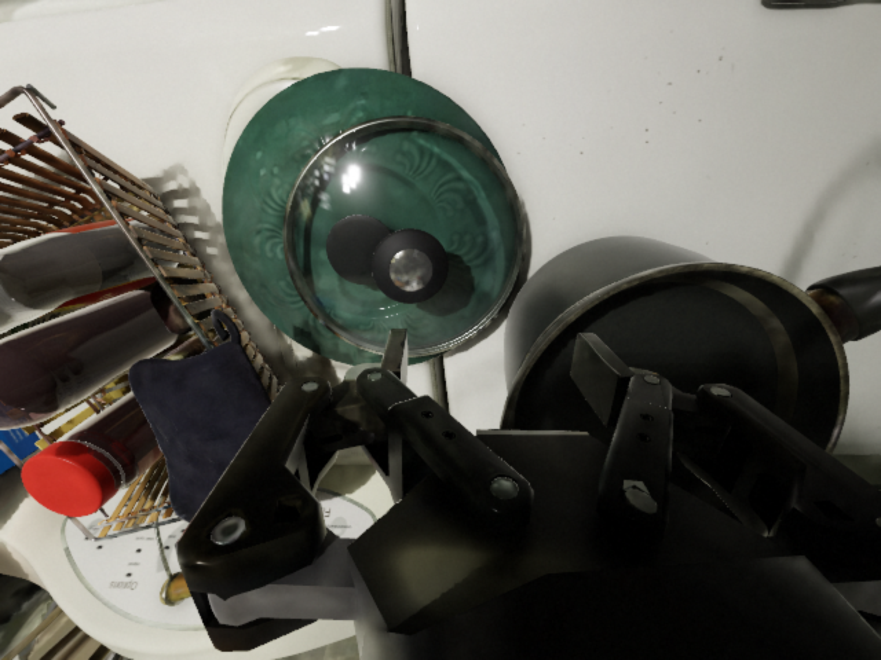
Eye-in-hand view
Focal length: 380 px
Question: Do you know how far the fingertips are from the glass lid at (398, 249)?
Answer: 11.1 cm

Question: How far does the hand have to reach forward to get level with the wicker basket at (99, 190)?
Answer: 11.0 cm

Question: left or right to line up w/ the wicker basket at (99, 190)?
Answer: left

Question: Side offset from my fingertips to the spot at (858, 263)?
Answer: right by 32.6 cm

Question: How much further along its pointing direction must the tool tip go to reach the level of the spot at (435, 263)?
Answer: 10.2 cm

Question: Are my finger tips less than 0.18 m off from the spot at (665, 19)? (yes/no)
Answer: no

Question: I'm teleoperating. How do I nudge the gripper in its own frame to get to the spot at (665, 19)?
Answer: right by 13.8 cm / up by 16.1 cm / forward by 16.2 cm

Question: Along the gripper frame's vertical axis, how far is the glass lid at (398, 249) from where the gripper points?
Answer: up by 2.0 cm

